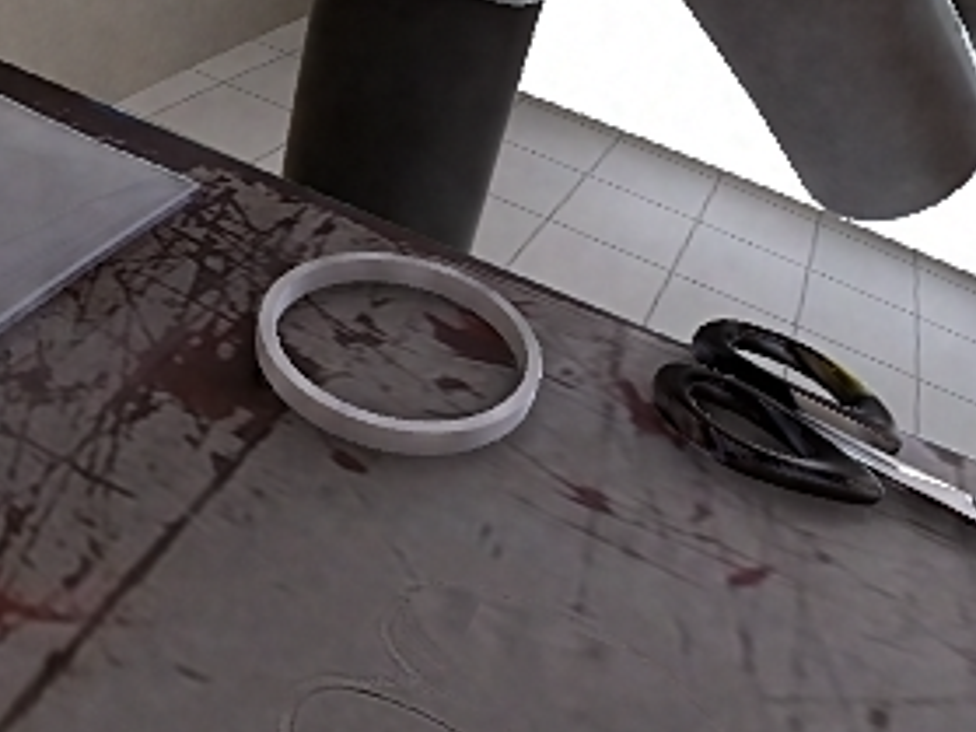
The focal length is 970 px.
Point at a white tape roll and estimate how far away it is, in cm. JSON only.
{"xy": [397, 432], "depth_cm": 24.5}
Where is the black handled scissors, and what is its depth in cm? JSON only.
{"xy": [834, 467], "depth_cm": 28.1}
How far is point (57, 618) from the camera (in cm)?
17.4
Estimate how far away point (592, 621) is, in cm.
22.0
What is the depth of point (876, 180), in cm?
34.2
